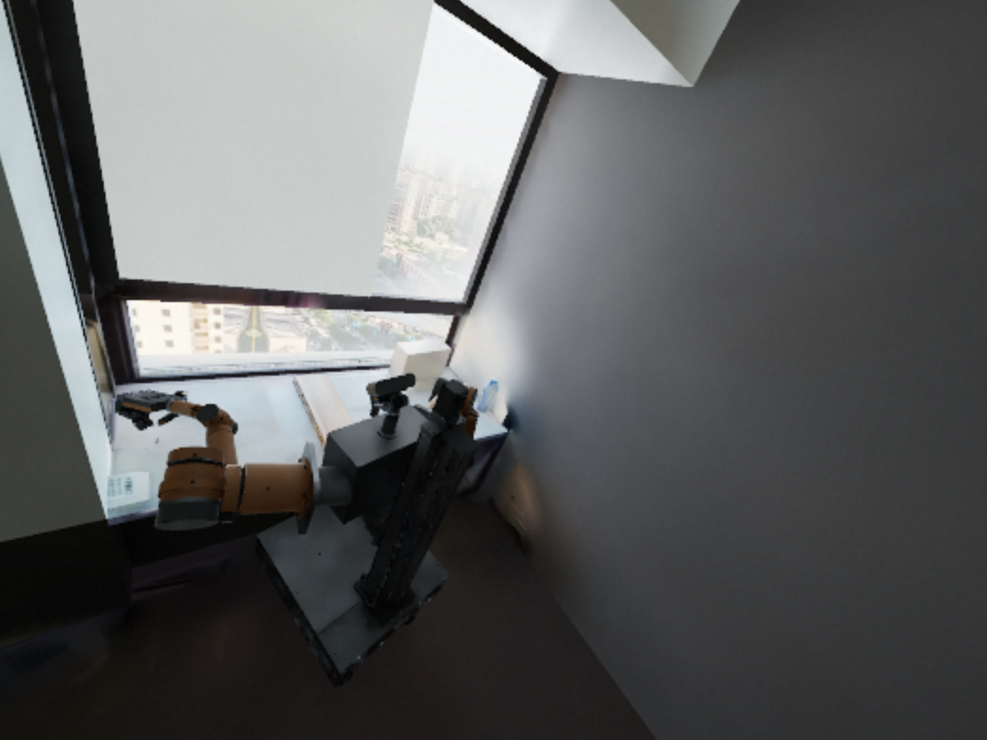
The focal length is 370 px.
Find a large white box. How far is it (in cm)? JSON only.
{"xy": [418, 359], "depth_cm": 226.6}
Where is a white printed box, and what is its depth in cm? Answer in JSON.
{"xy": [119, 493], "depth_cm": 121.9}
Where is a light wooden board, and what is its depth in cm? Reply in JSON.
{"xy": [319, 403], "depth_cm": 184.6}
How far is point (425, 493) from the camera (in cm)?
105.1
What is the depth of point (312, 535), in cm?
151.1
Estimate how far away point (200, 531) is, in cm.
162.9
